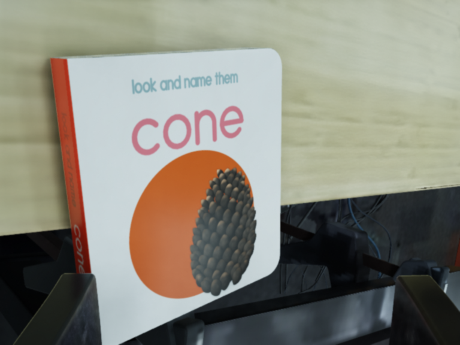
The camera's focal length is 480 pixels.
[INFO] point (75, 90) lateral position vs fingertips: left 5 cm
[INFO] the white board book near (214, 120) lateral position vs fingertips: left 1 cm
[INFO] point (178, 298) lateral position vs fingertips: left 2 cm
[INFO] remaining stroke from the fingertips to the white board book near (214, 120): 7 cm
[INFO] Wrist camera up/down from the tool axis toward the white board book near (214, 120): up
